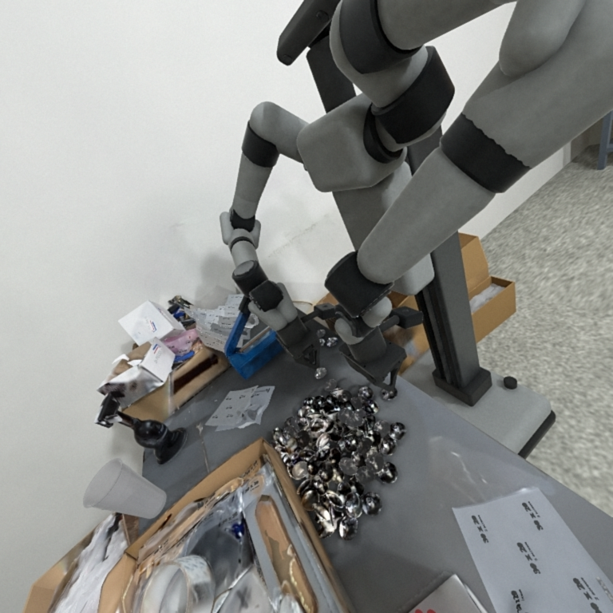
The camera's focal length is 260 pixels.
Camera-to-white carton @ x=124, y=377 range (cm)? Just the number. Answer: 66.2
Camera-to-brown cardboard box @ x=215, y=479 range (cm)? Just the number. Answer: 47.9
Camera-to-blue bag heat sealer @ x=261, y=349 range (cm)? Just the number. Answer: 73.2
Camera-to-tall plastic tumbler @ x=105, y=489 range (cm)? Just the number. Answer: 51.5
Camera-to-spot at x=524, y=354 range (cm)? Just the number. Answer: 120.2
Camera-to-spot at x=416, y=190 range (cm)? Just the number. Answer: 20.9
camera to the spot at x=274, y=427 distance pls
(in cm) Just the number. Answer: 57.2
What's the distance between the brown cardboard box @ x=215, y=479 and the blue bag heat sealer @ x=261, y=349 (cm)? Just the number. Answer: 32.3
